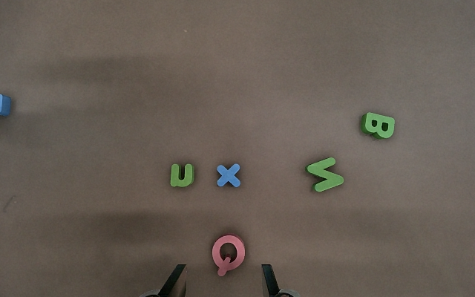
finger-to-pixel x=205, y=86 gap: 19.1 centimeters.
fingertip plane to pixel x=57, y=154: 4.6 centimeters.
jaw tip to pixel x=24, y=46 distance: 35.4 centimeters.
left or right from the jaws to pixel x=57, y=154: Left.
